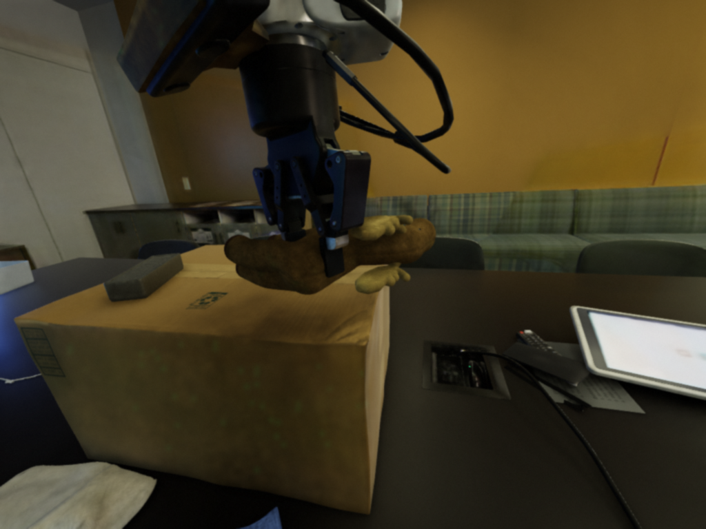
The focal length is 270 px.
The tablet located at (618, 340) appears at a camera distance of 54 cm.
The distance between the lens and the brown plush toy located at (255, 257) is 24 cm.
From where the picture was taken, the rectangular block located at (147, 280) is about 40 cm away.
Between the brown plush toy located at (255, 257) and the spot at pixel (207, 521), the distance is 37 cm.
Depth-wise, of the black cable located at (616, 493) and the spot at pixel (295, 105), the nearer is the spot at pixel (295, 105).
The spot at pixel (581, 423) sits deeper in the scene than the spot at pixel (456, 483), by 7 cm.
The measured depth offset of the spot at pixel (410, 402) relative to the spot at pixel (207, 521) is 16 cm.
